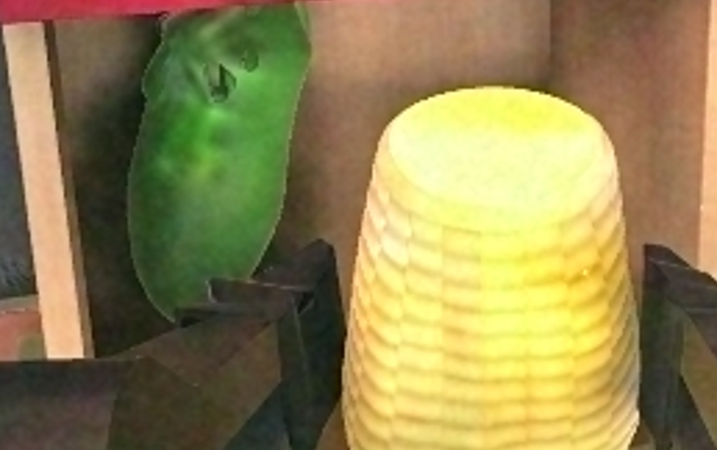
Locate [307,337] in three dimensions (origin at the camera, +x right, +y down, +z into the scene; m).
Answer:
(-0.006, 0.014, 0.182)

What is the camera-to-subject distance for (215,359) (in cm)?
15.3

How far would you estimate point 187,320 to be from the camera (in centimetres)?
16.8

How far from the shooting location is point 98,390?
12.4cm

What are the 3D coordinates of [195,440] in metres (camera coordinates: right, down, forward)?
(-0.016, 0.021, 0.143)

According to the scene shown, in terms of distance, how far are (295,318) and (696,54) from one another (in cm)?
9.5

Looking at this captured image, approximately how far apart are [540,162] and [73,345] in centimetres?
9.5

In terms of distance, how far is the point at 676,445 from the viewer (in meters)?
0.164

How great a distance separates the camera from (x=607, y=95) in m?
0.276

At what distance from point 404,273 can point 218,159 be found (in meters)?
0.116

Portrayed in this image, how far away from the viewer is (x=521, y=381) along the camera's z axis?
0.168 metres

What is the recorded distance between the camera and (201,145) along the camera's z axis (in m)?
0.271

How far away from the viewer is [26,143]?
21.0 centimetres

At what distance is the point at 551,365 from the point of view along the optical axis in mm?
165

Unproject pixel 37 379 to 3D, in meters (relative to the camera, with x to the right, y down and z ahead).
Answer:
(-0.027, 0.013, 0.126)
